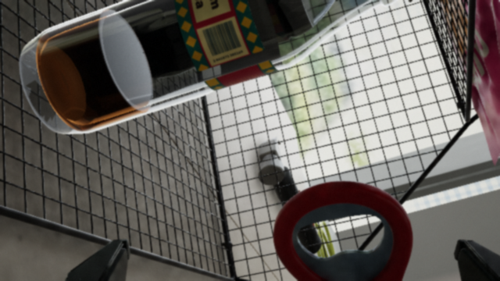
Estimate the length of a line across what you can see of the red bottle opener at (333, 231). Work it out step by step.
True size ≈ 4.6 cm
Edge pixels: (273, 231), (412, 231)
Size in pixels = 412 − 273 = 139 px
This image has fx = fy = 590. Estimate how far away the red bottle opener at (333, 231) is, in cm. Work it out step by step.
Distance from the camera = focal length × true size ÷ size in pixels = 590 × 4.6 ÷ 139 = 19.5 cm
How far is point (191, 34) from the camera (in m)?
0.246
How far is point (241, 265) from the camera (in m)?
0.525
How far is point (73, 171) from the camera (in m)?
0.294
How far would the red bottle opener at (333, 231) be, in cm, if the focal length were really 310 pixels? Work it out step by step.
Distance from the camera = focal length × true size ÷ size in pixels = 310 × 4.6 ÷ 139 = 10.3 cm
